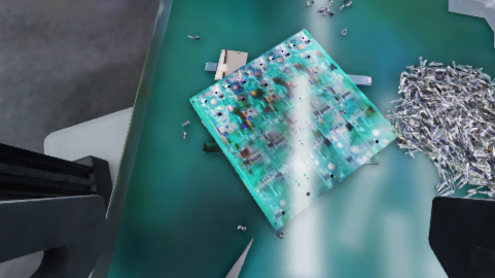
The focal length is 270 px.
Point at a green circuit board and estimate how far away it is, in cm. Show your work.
Position in the image: (280, 148)
Endpoints: (254, 59), (338, 183)
Size in pixels = sqrt((338 - 254)^2 + (183 - 59)^2) = 150 px
Physical size ≈ 14.8 cm
Distance from the camera = focal length * physical size / size in pixels = 270 * 14.8 / 150 = 26.6 cm
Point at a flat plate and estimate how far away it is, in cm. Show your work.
Position in the image: (227, 57)
Endpoints: (210, 72), (241, 52)
Size in pixels = sqrt((241 - 210)^2 + (72 - 52)^2) = 37 px
Physical size ≈ 4.0 cm
Distance from the camera = focal length * physical size / size in pixels = 270 * 4.0 / 37 = 29.2 cm
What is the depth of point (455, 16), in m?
0.306
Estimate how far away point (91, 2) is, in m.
1.240
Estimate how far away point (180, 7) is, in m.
0.311
